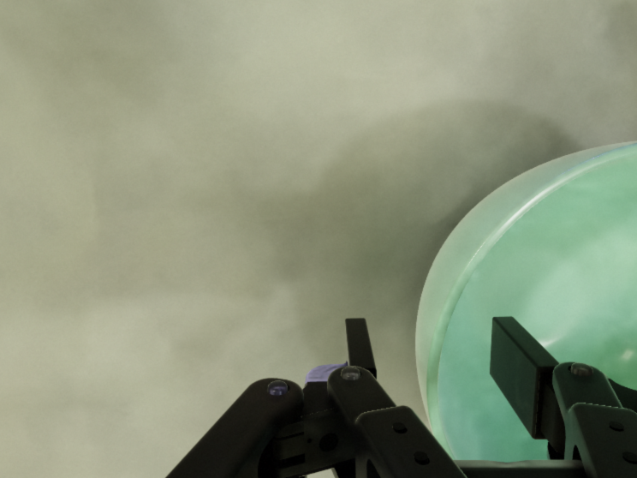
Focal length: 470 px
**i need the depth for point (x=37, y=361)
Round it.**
I'd estimate 21cm.

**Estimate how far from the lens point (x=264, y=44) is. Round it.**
Maybe 19cm.

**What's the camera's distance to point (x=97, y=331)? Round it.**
21cm, roughly.

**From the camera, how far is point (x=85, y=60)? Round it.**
18cm or so.

